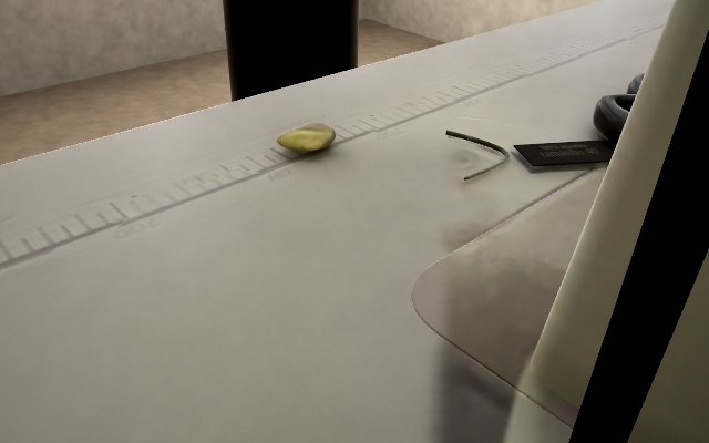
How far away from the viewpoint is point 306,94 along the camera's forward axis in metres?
0.257

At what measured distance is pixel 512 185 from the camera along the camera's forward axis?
19.4cm

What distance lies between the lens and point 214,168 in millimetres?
199

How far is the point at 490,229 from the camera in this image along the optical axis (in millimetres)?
172

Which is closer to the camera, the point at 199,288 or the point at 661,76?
the point at 661,76

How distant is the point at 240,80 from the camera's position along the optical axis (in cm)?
68.4

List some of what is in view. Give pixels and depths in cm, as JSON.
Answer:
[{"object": "black tag", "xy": [557, 153], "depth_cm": 21.0}]

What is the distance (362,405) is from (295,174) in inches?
3.82

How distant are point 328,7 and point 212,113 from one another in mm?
435

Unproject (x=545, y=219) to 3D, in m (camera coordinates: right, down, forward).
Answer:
(0.056, 0.000, 0.176)

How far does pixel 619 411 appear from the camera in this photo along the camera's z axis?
85 mm

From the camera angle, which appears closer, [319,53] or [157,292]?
[157,292]

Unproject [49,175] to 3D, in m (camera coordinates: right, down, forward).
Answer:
(-0.098, -0.015, 0.193)

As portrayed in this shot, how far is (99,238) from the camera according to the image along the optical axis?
0.164m

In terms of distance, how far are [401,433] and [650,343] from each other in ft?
0.169

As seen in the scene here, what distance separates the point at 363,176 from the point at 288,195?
0.027m

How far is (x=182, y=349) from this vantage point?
12.9 cm
